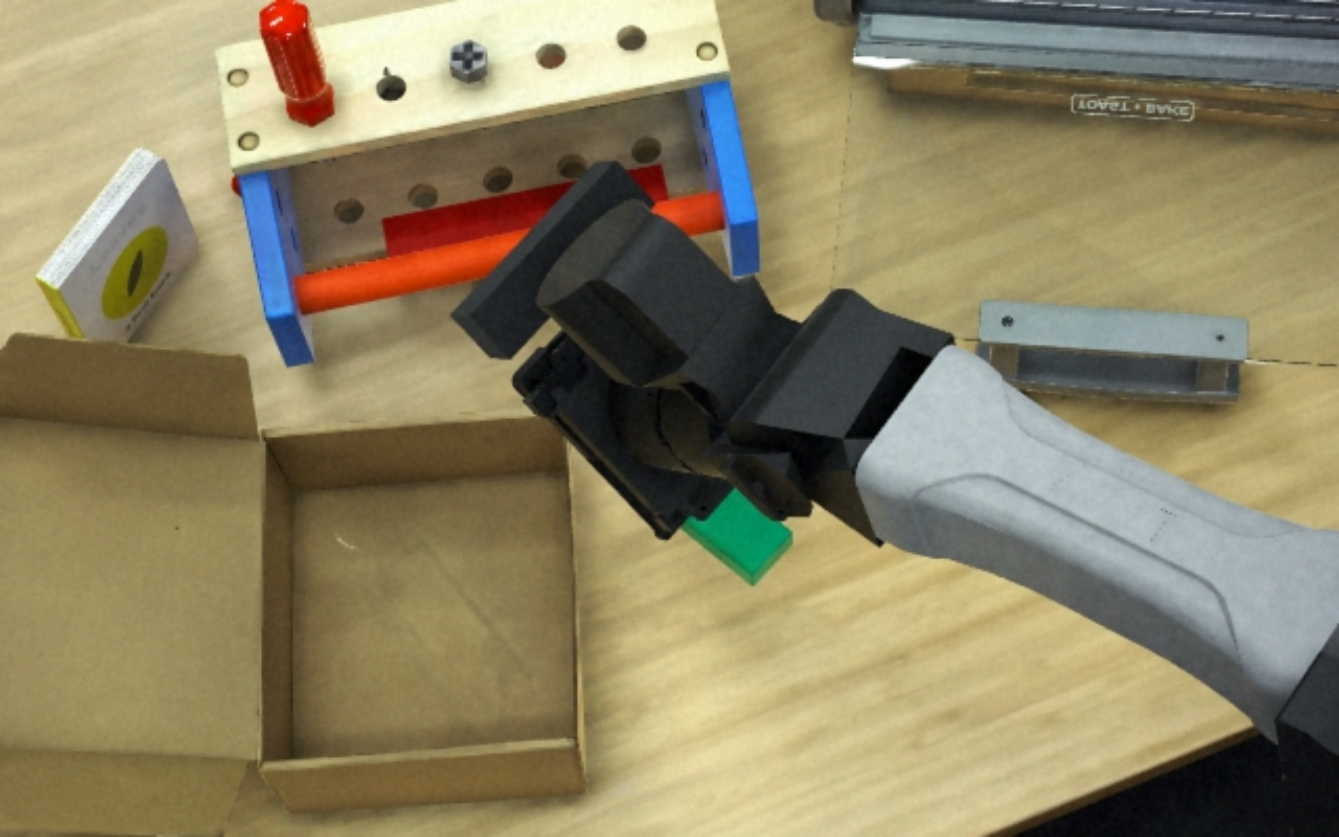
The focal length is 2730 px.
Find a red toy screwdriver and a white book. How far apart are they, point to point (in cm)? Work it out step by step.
Red toy screwdriver: at (300, 88), depth ≈ 130.1 cm
White book: at (111, 279), depth ≈ 137.3 cm
Difference in the image plane ≈ 13.6 cm
Depth difference = 137.3 − 130.1 = 7.2 cm
Distance = √(difference in the image plane² + depth difference²) = √(13.6² + 7.2²) = 15.4 cm
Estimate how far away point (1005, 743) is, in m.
1.309
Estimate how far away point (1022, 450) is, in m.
0.960
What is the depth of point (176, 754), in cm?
124.4
